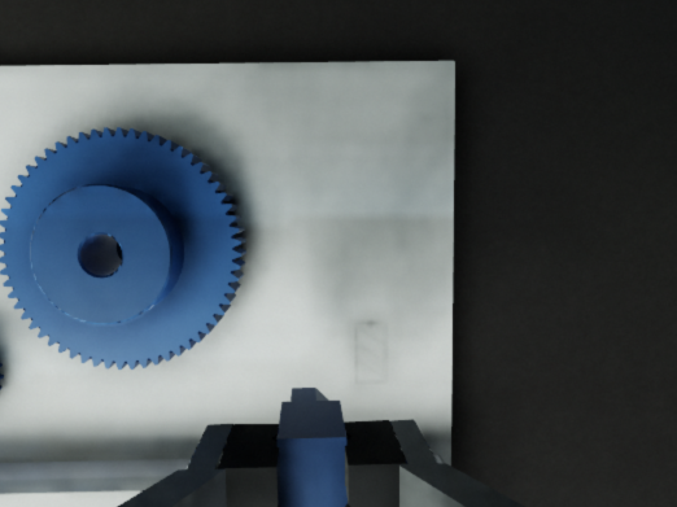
1. The large blue round gear seen at <166, 310> or the spot at <617, 307>: which one is farther away from the camera?
spot at <617, 307>
2. Estimate depth: the spot at <48, 201>. [inches] Digits only.
4.0
3. Tell which is farther away: the spot at <319, 431> or the spot at <472, 147>.
spot at <472, 147>
4. Camera distance of the spot at <606, 357>? [inches] Digits only.
5.3
5. How far is the large blue round gear seen at <166, 310> located from the spot at <606, 357>? [inches] Digits only.
5.2
